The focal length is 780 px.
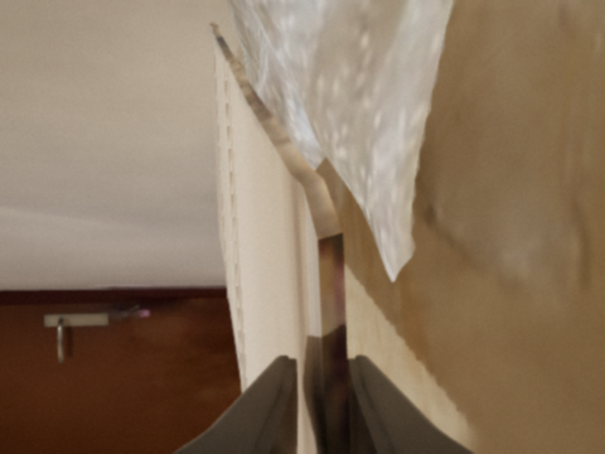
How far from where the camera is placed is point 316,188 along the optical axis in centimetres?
10.0

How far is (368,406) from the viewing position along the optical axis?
8.2 cm

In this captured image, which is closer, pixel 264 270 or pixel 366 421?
pixel 366 421

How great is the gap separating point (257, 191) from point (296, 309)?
5.4cm

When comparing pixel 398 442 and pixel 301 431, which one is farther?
pixel 301 431

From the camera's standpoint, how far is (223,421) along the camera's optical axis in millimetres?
75

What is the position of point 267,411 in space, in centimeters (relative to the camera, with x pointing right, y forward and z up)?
(-0.3, 7.9, -1.9)

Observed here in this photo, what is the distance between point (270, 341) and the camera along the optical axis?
16.5 centimetres

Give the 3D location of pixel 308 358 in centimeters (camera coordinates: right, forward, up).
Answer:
(0.1, 11.2, -1.9)

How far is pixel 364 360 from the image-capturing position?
0.341 feet

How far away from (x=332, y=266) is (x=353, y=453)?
0.98 inches

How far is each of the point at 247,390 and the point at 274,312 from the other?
6.4cm

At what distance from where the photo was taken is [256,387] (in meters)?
0.089

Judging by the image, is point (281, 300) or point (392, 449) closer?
point (392, 449)

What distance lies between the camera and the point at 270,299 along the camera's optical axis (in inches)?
6.20

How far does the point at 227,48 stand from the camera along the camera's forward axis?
29.1 centimetres

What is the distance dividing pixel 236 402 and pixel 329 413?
0.013 metres
